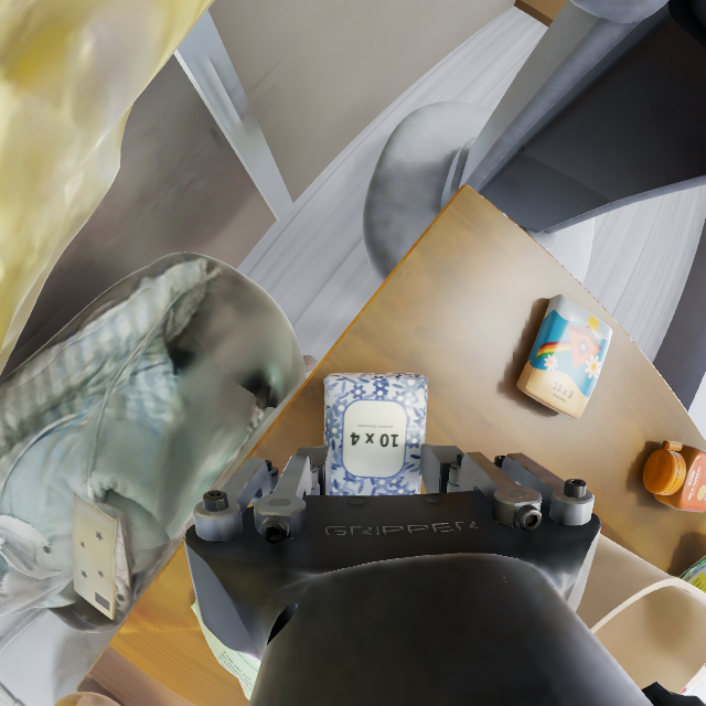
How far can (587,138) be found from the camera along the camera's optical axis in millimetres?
266

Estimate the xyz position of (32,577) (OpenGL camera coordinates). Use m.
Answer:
(-0.374, -0.262, -0.245)

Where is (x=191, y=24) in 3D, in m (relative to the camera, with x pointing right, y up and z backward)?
(-0.083, 0.168, -0.118)

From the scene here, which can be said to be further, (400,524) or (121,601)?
(121,601)

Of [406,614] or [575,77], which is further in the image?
[575,77]

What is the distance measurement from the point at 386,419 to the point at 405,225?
2.020ft

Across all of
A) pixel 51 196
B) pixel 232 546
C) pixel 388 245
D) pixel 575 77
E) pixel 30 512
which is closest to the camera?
pixel 232 546

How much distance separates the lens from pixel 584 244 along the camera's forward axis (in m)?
0.698

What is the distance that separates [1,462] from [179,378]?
24.6 centimetres

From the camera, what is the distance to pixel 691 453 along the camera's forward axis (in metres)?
0.190

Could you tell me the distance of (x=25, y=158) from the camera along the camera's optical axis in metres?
0.084

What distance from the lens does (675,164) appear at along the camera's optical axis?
0.214 m

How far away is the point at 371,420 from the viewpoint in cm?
16.2

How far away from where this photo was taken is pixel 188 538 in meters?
0.062

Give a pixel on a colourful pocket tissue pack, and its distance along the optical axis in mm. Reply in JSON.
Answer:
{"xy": [553, 360], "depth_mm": 199}

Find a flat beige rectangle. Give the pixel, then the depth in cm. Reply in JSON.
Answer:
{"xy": [99, 557], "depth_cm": 27.7}

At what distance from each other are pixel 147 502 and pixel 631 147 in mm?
580

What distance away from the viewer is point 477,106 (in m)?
0.702

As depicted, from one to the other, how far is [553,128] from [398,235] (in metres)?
0.435
